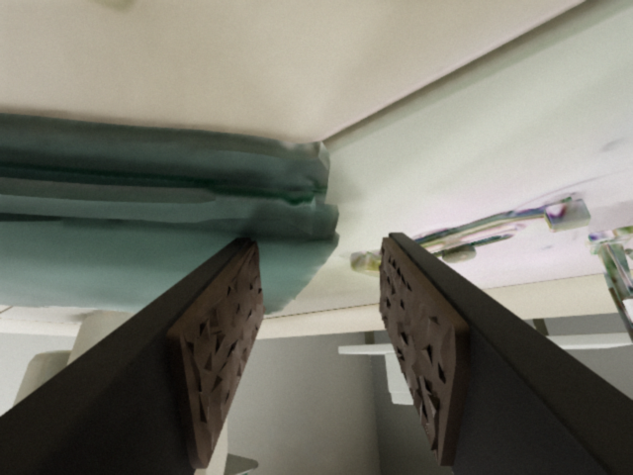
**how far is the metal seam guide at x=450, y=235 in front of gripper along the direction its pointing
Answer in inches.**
0.9

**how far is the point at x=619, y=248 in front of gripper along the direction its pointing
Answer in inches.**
0.5

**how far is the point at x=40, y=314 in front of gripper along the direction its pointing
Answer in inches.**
5.8

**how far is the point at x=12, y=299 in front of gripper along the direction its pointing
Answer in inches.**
1.9

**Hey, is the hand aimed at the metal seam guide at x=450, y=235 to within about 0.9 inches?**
nope

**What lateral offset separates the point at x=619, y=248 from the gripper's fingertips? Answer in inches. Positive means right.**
+3.8

